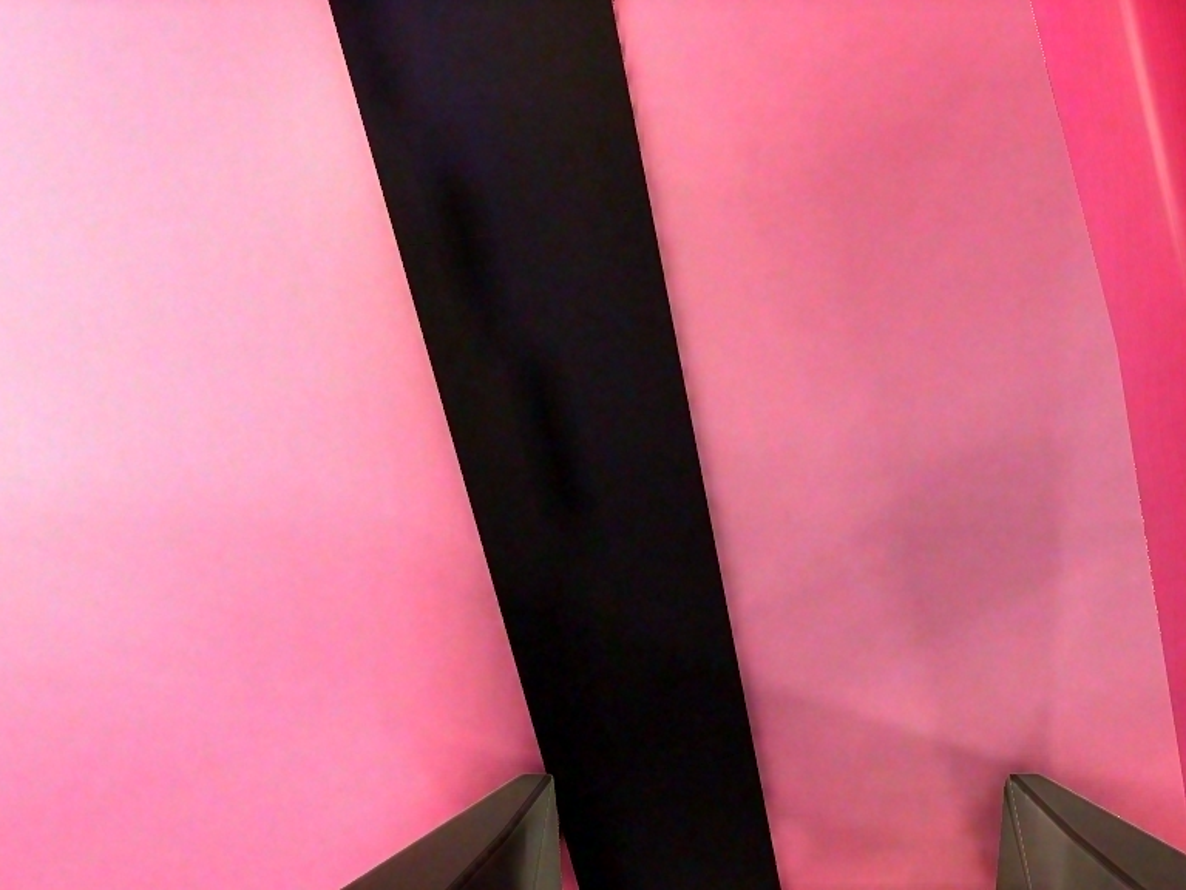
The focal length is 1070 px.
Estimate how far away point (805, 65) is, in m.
0.07
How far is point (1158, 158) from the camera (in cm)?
6.9
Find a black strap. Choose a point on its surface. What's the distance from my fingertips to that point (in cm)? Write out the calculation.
Where the fingertips would meet: pixel (779, 842), depth ≈ 8.9 cm
Black strap: pixel (593, 563), depth ≈ 7.8 cm
Ahead = object depth - fingertip depth = 7.8 - 8.9 = -1.1 cm
Right of the fingertips ≈ -1.4 cm
Down from the fingertips ≈ -2.4 cm
Straight-line distance = √(ahead² + right² + down²) = √((-1.1)² + (-1.4)² + (-2.4)²) = 3.0 cm
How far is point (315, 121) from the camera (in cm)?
6.8
